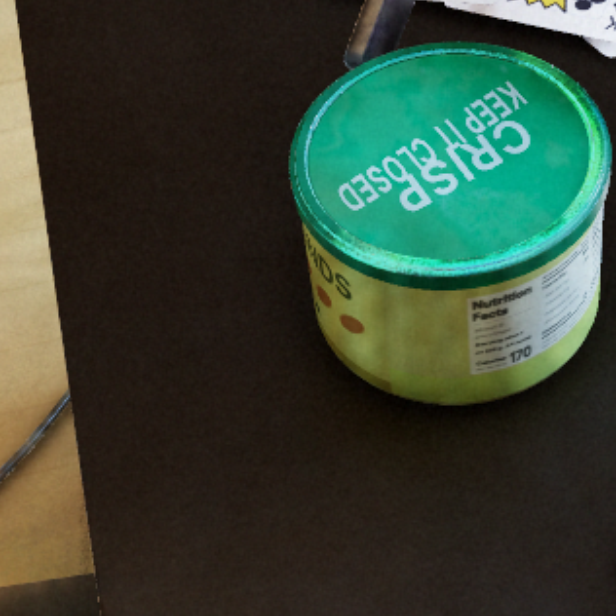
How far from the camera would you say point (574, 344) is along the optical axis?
52.4 centimetres

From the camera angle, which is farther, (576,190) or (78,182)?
(78,182)

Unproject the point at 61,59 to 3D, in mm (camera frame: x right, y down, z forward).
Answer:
(-86, -86, 631)

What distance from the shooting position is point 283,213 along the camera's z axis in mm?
576

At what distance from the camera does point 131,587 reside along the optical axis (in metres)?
0.497

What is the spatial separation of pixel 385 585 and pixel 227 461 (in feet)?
0.201

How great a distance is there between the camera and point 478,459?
51.2 centimetres

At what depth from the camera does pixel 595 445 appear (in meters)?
0.511

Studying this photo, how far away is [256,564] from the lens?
49.8cm

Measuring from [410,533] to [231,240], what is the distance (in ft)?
0.398

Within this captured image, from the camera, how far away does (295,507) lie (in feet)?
1.666

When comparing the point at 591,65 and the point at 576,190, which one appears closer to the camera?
the point at 576,190

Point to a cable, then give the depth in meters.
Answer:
[16, 459], 1.419 meters

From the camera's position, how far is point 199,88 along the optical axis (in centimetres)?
61.5

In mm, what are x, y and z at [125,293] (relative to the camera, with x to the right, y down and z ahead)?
(-56, -5, 562)

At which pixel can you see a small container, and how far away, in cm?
(427, 334), 49.7 cm

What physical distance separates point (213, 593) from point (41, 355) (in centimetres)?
101.8

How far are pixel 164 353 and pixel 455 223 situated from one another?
108mm
